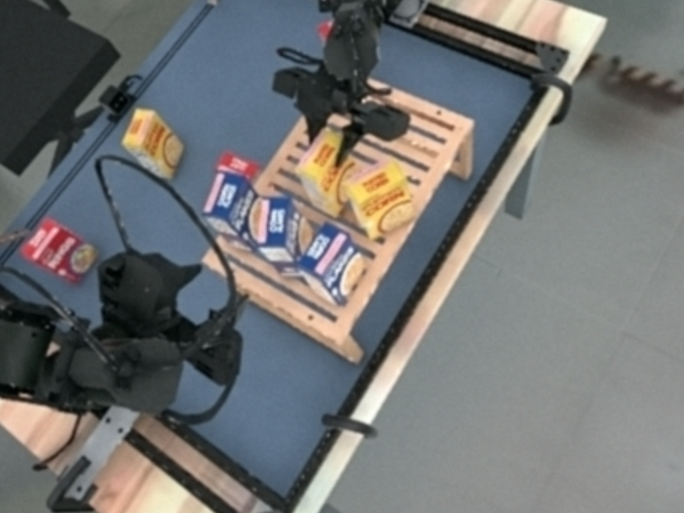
Tell me the distance from the camera to the red cereal box @ (x=58, y=242). Report lengths in cm.

109 cm

Tell me the distance from the camera to the wooden slatted shelf @ (x=446, y=122). Report lengths in cm.

95 cm

How do point (x=232, y=151) and the blue cereal box @ (x=334, y=256) compare, which is closer to the camera?

the blue cereal box @ (x=334, y=256)

depth from camera for point (x=328, y=210)
Report lengths in cm.

91 cm

Distance of point (x=19, y=266) from the lens? Report lengths in cm.

121 cm

What's the as-the-crow-flies distance from point (x=328, y=210) to the blue cereal box @ (x=334, y=256)? Report lengths in cm.

15 cm

Is the yellow cereal box @ (x=322, y=195) nearer the camera than point (x=141, y=138), or is it the reverse?

the yellow cereal box @ (x=322, y=195)

